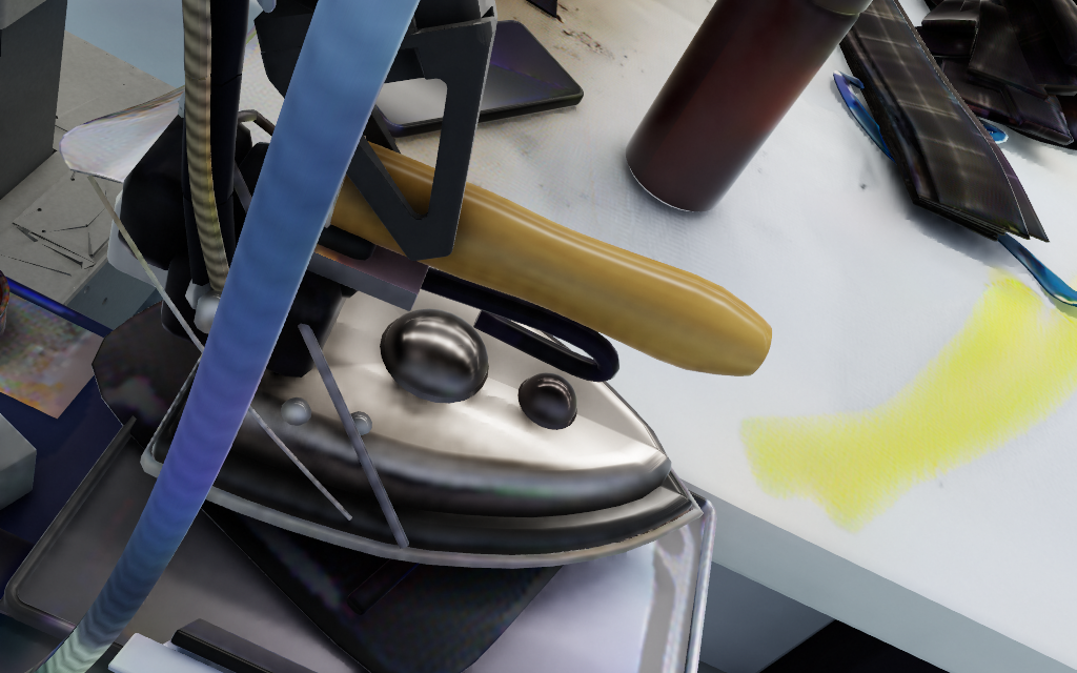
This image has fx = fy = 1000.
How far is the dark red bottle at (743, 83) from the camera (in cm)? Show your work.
True size ≈ 6.8 cm
Opposite edges: (690, 43), (785, 115)
Size in the image = √((785 - 690)² + (115 - 43)²) = 119 px
Depth = focal length × true size / size in the image = 1000 × 6.8 / 119 = 57.1 cm
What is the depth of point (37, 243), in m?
1.023
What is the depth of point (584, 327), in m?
0.370
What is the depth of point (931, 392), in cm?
61.1
